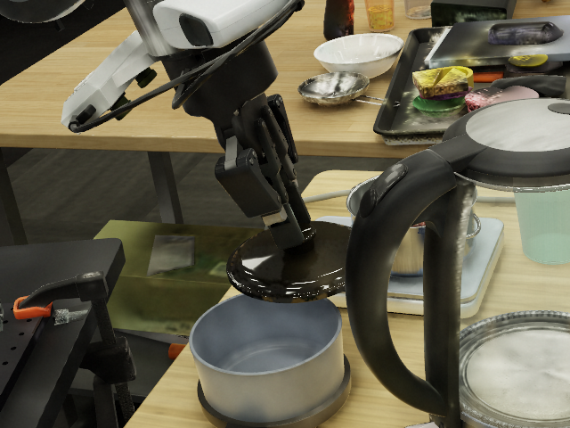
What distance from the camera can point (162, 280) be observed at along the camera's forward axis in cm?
204.7

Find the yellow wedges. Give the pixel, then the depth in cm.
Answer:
(428, 87), 147.9 cm

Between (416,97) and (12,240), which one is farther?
(12,240)

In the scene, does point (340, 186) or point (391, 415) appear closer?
point (391, 415)

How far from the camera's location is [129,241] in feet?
7.262

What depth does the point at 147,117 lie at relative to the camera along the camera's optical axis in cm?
170.5

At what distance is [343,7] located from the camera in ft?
6.132

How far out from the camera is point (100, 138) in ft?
5.453

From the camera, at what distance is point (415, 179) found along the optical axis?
2.065 ft

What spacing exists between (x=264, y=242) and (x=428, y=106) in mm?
792

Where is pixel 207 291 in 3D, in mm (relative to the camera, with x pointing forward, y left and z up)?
(2017, 155, -155)

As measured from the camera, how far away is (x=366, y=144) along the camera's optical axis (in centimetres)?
148.8

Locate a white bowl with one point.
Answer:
[386, 48]

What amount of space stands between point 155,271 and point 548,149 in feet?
4.989

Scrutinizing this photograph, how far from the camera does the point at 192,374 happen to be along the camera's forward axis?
0.866m

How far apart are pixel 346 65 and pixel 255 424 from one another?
1001 mm

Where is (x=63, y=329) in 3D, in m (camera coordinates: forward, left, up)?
(1.025, 0.227, -0.118)

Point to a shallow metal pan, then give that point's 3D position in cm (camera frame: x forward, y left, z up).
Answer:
(329, 89), at (167.0, -7.4, 20.7)

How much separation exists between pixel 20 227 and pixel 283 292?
127.6cm

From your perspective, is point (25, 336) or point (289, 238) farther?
point (25, 336)
